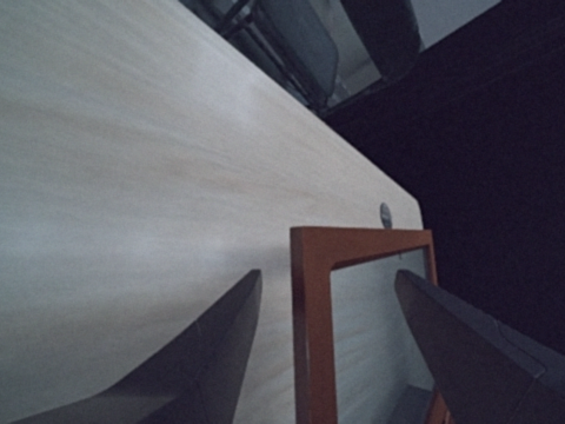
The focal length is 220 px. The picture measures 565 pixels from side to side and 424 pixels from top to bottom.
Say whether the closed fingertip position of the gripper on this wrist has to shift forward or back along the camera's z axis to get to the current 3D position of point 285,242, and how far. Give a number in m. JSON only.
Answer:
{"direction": "forward", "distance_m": 0.077}

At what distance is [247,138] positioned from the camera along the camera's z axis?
6.53 inches

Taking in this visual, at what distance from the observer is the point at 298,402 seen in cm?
8.3

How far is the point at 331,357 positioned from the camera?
0.300 feet

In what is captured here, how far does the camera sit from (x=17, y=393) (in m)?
0.08

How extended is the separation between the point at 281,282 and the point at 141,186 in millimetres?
106

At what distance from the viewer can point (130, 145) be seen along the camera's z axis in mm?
112

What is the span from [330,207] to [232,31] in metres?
0.82

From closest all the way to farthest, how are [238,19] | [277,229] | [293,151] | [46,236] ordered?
[46,236] < [277,229] < [293,151] < [238,19]

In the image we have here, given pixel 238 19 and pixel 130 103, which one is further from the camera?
pixel 238 19

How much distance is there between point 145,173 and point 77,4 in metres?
0.08

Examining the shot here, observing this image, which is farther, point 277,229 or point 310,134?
point 310,134

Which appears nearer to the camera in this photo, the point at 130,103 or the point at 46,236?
the point at 46,236

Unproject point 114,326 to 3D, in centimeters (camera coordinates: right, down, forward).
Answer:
(-6.7, 4.7, 9.5)

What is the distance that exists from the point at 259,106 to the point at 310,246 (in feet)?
0.46

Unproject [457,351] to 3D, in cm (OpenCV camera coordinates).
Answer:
(5.0, 4.0, 5.8)

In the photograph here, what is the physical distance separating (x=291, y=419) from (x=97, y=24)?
24.8cm

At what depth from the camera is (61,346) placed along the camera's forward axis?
0.276 ft

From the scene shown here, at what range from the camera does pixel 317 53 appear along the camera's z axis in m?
0.78

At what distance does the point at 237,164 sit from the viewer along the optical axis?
15.4 centimetres

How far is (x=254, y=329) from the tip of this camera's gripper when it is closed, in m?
0.04

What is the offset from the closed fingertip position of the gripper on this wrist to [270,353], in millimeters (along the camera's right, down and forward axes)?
(-28, 62, 47)

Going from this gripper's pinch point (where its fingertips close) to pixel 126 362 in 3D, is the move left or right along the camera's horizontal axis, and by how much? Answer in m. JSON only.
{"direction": "left", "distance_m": 0.084}

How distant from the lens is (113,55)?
0.12 meters

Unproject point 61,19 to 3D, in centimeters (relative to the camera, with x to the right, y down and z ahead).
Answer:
(-9.5, -8.4, 10.3)

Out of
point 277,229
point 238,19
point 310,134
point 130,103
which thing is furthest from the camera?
point 238,19

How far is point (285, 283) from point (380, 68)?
0.75 metres
